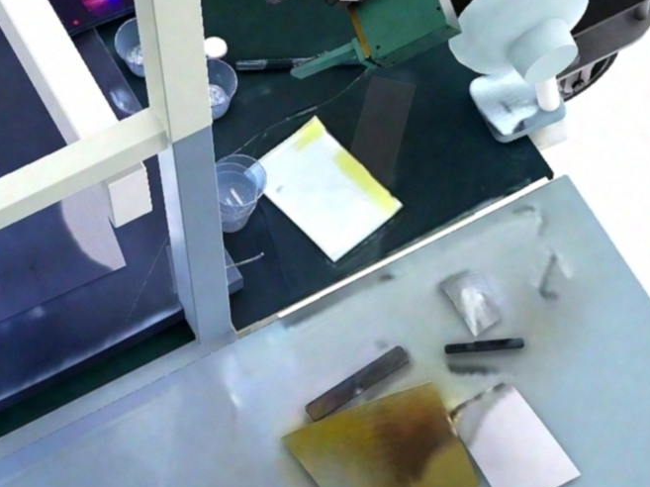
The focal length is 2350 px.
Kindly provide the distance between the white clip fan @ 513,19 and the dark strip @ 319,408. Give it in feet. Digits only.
1.5
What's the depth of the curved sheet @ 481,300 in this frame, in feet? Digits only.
8.3
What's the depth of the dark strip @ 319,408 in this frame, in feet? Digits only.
8.2
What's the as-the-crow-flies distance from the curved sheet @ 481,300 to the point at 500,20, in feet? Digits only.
1.0
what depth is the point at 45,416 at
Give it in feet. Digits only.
8.2
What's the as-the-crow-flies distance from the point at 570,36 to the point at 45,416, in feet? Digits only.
2.3
